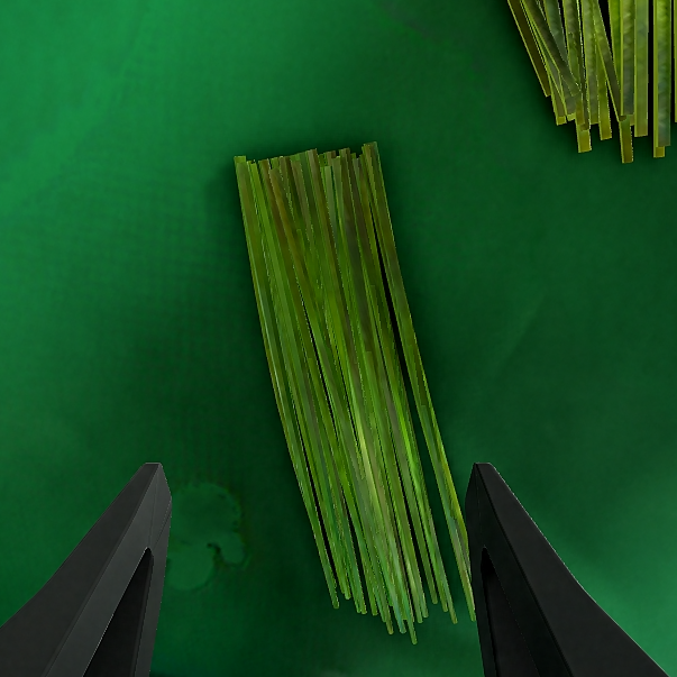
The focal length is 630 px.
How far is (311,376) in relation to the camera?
174 mm

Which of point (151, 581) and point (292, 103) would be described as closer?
point (151, 581)

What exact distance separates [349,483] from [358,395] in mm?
29

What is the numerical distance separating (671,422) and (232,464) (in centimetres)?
13.0

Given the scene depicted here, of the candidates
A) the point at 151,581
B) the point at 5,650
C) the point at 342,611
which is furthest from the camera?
the point at 342,611

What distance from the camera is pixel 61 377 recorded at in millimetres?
181

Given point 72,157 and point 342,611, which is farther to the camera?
point 342,611

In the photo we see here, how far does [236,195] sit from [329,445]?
0.246 feet

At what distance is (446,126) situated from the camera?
162 mm

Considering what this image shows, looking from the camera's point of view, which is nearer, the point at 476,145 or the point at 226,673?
the point at 476,145

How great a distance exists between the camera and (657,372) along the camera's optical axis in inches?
7.14

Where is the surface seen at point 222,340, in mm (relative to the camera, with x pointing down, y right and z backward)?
(1, -33, -178)

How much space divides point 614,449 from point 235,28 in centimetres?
15.7

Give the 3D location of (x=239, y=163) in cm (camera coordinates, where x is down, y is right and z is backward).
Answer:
(-4.4, -2.5, -15.7)

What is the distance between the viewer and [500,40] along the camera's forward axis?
156mm

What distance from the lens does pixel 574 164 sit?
0.165 m

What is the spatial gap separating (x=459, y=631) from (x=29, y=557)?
0.458 feet

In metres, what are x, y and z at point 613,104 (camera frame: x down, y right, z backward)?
(-0.058, 0.068, -0.156)

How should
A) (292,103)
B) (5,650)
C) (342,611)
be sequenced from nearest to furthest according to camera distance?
(5,650), (292,103), (342,611)

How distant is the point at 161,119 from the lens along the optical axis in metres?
0.161

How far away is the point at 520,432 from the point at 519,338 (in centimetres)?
2.9

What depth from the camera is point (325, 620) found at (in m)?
0.206

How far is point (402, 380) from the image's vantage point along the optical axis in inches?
7.04
